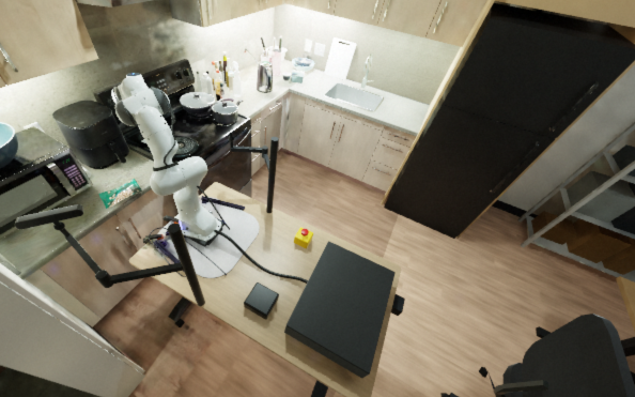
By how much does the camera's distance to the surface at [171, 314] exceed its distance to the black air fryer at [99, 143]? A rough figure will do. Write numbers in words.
twenty-eight centimetres
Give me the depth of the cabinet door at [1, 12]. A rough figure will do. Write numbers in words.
eighty-four centimetres
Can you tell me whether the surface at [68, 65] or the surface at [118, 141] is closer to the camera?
the surface at [68, 65]
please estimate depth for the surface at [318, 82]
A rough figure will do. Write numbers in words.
two hundred eighty-three centimetres
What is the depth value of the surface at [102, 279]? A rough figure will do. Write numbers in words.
seventy-three centimetres
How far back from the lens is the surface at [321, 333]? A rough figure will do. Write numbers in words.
one hundred four centimetres
